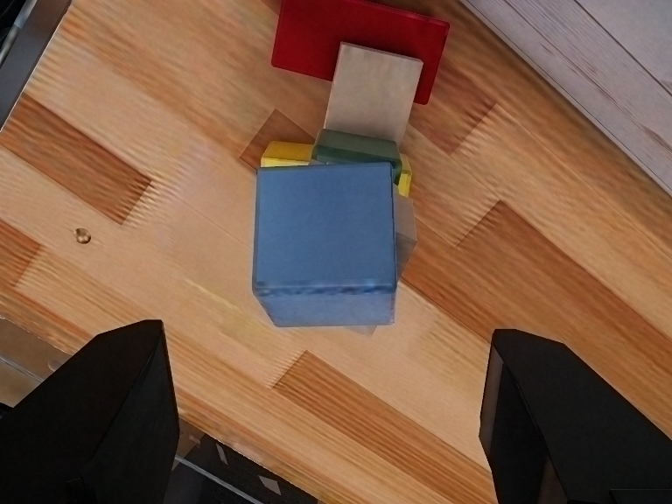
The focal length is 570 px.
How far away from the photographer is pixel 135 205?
26.3 centimetres

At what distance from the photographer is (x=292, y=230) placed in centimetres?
11.9

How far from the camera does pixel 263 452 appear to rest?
320 millimetres

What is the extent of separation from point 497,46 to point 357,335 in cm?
14.8

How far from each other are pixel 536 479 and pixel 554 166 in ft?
0.680

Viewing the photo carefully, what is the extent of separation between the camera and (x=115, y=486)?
0.225 feet

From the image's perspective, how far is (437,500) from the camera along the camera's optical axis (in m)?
0.334

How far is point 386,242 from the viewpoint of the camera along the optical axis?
11.7 centimetres

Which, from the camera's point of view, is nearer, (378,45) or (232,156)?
(378,45)

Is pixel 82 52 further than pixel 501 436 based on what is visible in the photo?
Yes

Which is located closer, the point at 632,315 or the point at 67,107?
the point at 67,107

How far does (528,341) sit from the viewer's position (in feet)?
0.302

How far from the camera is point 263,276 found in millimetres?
116

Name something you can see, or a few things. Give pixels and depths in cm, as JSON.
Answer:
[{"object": "blue block", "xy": [307, 236], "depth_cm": 11.8}, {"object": "plain wooden plank", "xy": [381, 93], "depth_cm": 19.8}]

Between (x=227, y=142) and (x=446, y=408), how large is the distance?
178 mm

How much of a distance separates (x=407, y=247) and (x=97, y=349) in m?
0.071

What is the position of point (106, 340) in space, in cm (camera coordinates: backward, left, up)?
(-8.9, 3.6, -1.4)

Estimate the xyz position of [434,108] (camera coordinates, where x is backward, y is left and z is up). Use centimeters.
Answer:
(-24.5, -4.2, 6.1)
